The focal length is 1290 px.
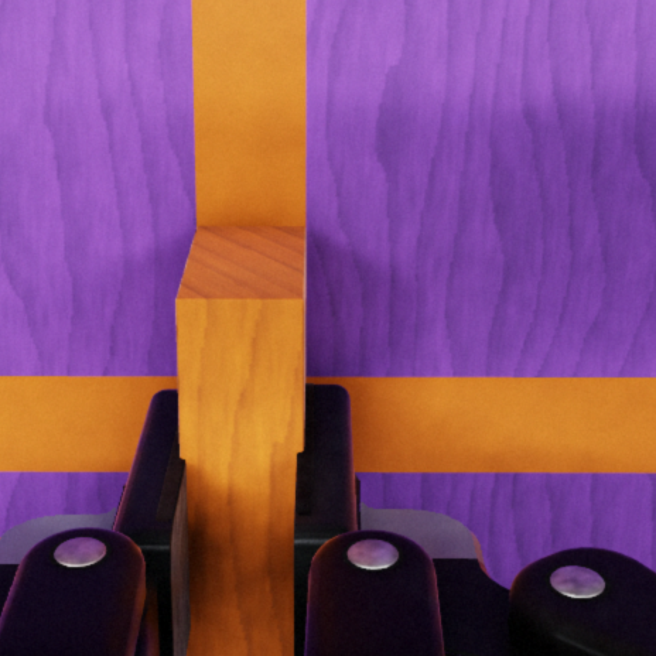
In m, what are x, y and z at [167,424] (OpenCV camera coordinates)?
(-0.019, 0.011, 0.156)

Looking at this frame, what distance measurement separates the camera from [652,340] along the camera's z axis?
171mm

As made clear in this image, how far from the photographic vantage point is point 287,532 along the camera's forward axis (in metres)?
0.15

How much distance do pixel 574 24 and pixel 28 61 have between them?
67mm

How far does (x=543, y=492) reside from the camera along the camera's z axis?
179mm

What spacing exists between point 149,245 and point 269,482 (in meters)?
0.04

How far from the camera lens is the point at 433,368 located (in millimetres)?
172

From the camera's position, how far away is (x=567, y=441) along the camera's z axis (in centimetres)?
17.6

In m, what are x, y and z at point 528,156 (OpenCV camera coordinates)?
(0.025, -0.022, 0.161)

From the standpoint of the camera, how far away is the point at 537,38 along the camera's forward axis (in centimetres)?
15.5

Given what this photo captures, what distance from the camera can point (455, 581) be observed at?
12.9 cm

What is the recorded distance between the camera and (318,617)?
0.382 feet

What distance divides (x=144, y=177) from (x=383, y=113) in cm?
3.1

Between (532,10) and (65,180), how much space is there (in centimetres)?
6.2

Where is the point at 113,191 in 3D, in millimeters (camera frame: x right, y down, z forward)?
(-27, -17, 162)

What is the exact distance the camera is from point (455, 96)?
15.8 centimetres
